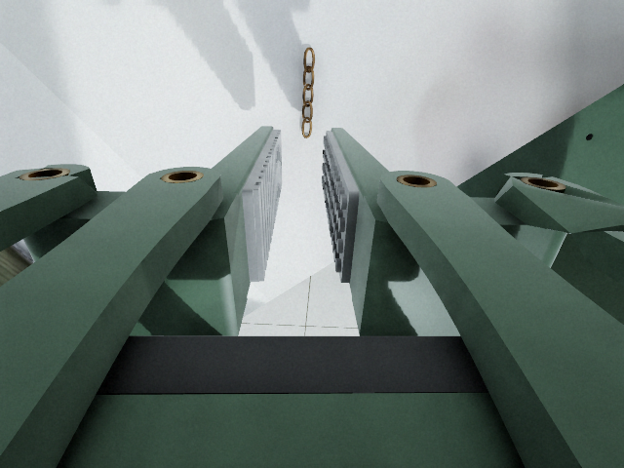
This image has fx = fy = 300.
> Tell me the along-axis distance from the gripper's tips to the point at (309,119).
~4.0 cm
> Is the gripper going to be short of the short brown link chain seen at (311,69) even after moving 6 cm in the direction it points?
no
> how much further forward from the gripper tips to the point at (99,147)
~4.4 cm
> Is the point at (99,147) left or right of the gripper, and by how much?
left 10.5 cm
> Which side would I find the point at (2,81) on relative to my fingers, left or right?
left
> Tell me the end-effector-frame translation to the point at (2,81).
left 14.0 cm, up 2.6 cm and forward 4.5 cm
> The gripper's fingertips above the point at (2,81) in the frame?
no
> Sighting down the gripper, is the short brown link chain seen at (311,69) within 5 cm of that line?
yes
